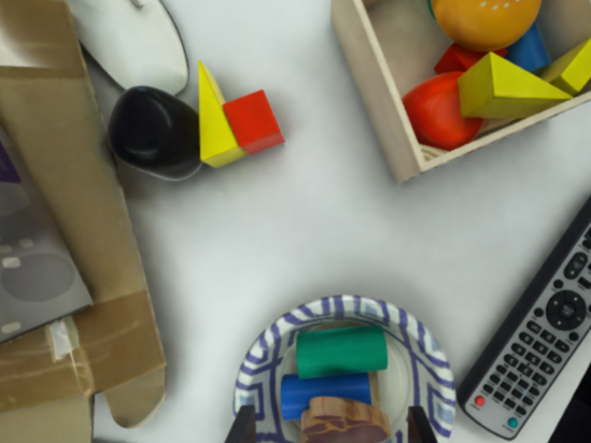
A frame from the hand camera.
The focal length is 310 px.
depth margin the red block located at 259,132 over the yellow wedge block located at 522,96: 5 centimetres
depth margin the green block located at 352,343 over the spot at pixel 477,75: 3 centimetres
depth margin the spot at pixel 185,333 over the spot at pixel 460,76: 6 centimetres
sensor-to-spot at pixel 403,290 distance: 23 centimetres
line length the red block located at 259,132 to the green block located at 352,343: 15 centimetres
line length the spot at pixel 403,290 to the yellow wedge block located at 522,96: 15 centimetres
